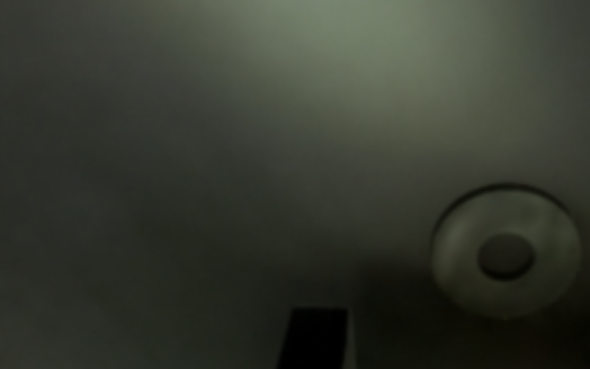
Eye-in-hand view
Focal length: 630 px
- is the camera less than 4 cm away from the washer at (465,271)
= no
- is the camera less than 5 cm away from the spot at pixel (257,271)
= no
- is the camera less than 6 cm away from the spot at pixel (1,259)
= no
- is the camera less than 3.8 cm away from the spot at pixel (498,259)
= no
- is the camera less than 10 cm away from the spot at pixel (406,7)
= yes
- is the camera less than 5 cm away from the spot at pixel (257,12)
= no
- How far away from the viewer does the spot at pixel (460,61) sit in cm? Just the number.
= 6.7
- Range to the spot at pixel (25,340) in cm? Just the number.
= 9.5
